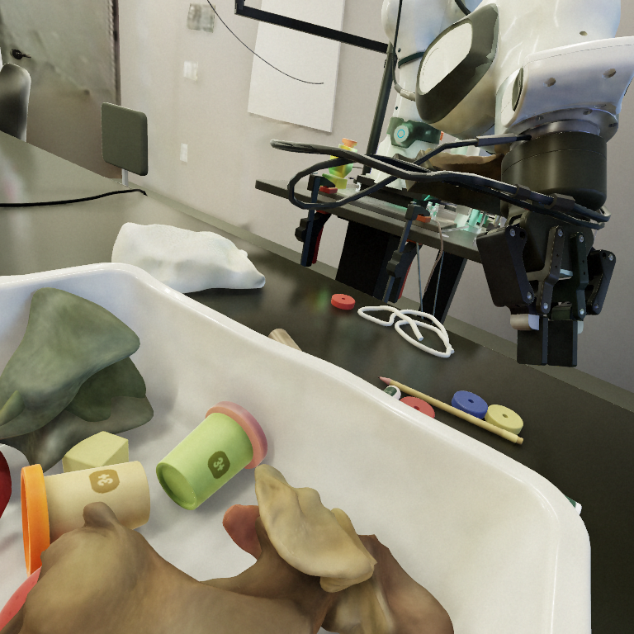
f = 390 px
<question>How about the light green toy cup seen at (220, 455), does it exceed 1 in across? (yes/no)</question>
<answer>yes</answer>
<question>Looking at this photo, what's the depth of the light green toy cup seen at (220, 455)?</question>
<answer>approx. 9.8 in</answer>
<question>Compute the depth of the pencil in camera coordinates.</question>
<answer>approx. 15.8 in</answer>
